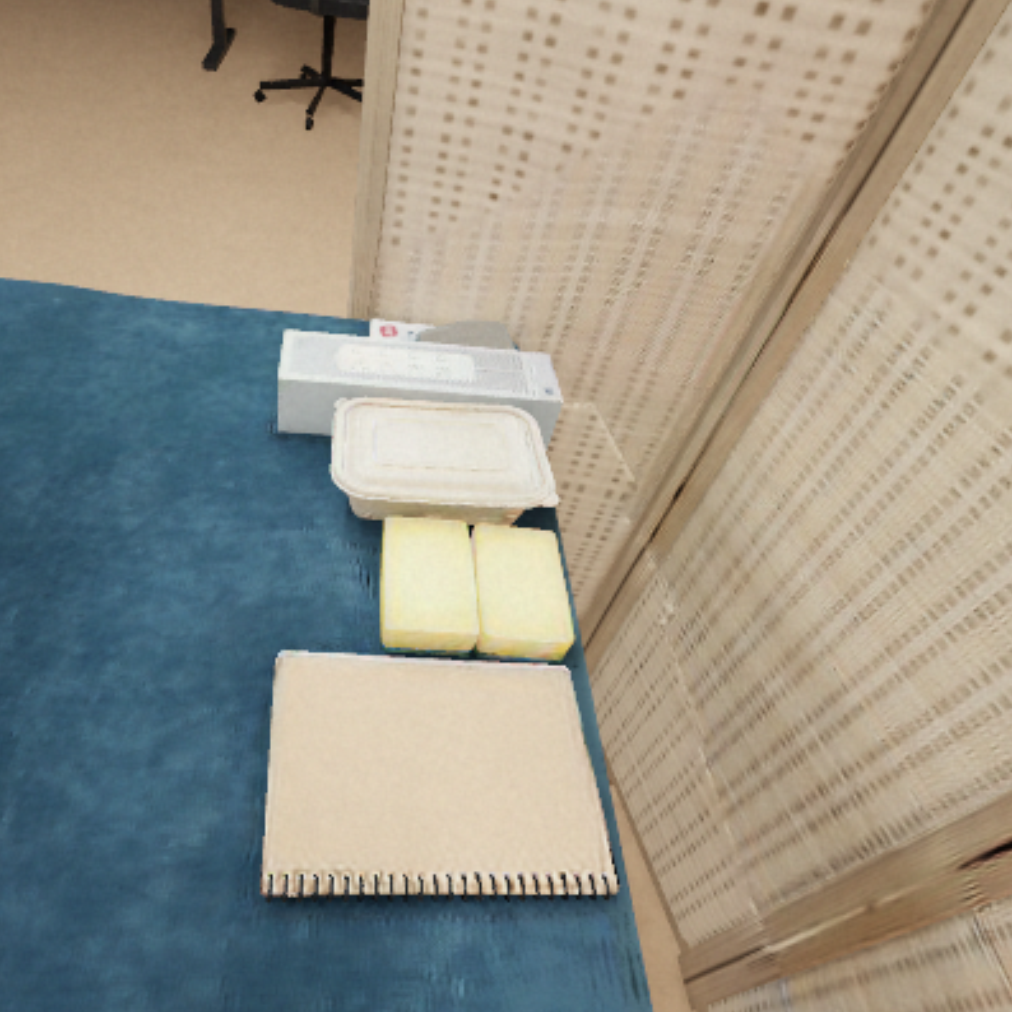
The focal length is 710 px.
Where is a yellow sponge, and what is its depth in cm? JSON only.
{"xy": [541, 633], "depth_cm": 50.8}
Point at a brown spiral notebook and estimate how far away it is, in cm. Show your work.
Position in the image: (345, 811)
Endpoints: (268, 776), (593, 776)
Size in the image = 593 − 268 = 325 px
Physical size ≈ 20.7 cm
Distance = focal length × physical size / size in the image = 710 × 20.7 / 325 = 45.2 cm
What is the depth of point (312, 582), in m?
0.553
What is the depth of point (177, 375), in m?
0.706
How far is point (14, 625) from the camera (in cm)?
49.7
